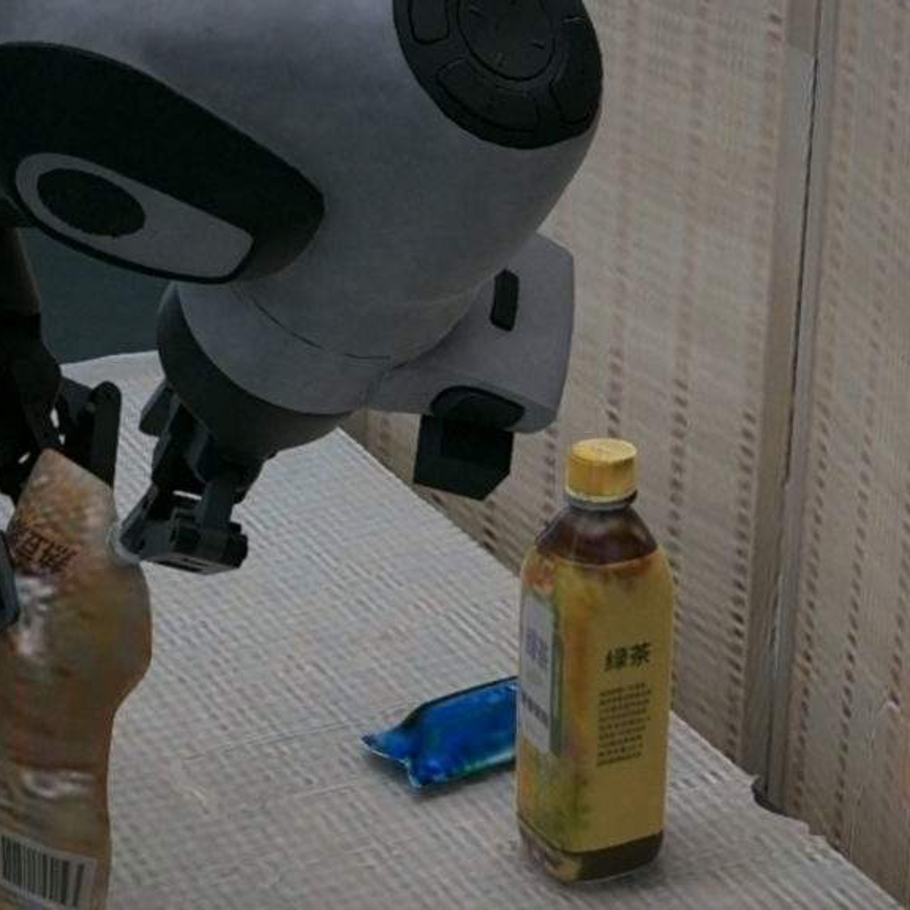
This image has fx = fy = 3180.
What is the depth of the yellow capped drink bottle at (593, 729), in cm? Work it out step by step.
Physical size: about 18.3 cm
Opposite edges: (590, 883), (599, 502)
Apparent size = sqrt((599 - 590)^2 + (883 - 502)^2) = 381 px
Depth = focal length * physical size / apparent size = 3180 * 18.3 / 381 = 152.7 cm
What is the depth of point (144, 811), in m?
1.53
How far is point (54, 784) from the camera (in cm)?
124.6
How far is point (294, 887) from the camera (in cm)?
146.6
